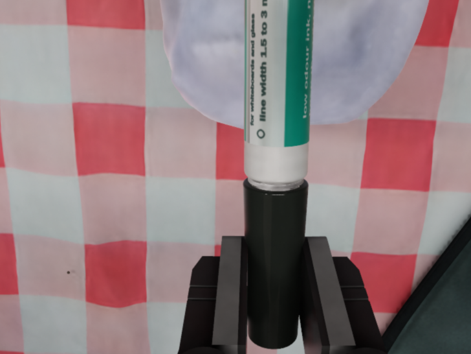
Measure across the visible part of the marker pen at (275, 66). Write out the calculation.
Physical span ~ 1.5 cm
Opposite edges: (243, 66), (311, 66)
Span in pixels = 311 - 243 = 68 px
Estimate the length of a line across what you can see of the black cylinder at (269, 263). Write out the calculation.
Physical span ~ 1.3 cm
Opposite edges: (247, 263), (301, 264)
Span in pixels = sqrt((301 - 247)**2 + (264 - 263)**2) = 54 px
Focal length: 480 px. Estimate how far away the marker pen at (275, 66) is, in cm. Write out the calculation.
Distance = focal length * physical span / span in pixels = 480 * 1.5 / 68 = 10.6 cm
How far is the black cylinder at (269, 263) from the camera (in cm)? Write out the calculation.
Distance = focal length * physical span / span in pixels = 480 * 1.3 / 54 = 11.6 cm
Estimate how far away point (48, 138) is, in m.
0.270
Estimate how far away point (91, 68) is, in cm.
26.2
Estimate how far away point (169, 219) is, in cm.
28.6
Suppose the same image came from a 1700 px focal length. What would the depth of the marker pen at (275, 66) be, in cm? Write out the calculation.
Distance = focal length * physical span / span in pixels = 1700 * 1.5 / 68 = 37.5 cm
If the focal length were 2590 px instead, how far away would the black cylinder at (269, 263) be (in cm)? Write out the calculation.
Distance = focal length * physical span / span in pixels = 2590 * 1.3 / 54 = 62.4 cm
